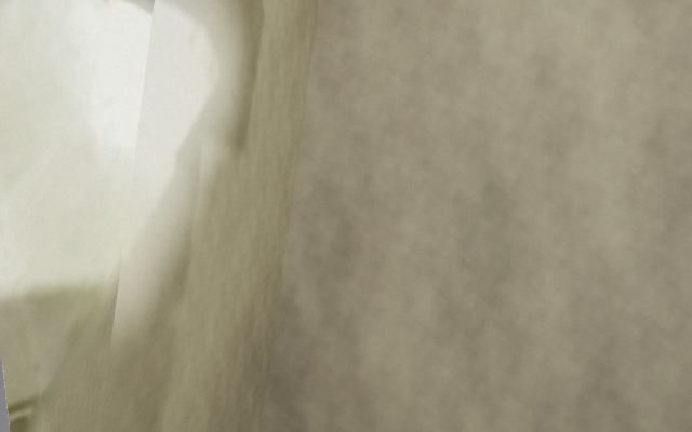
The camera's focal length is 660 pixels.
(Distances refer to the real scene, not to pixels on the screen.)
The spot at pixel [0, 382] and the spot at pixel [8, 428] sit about 0.7 centimetres from each other.
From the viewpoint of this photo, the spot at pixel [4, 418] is 9.5 centimetres away.
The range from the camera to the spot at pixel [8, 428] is 9.6 centimetres.
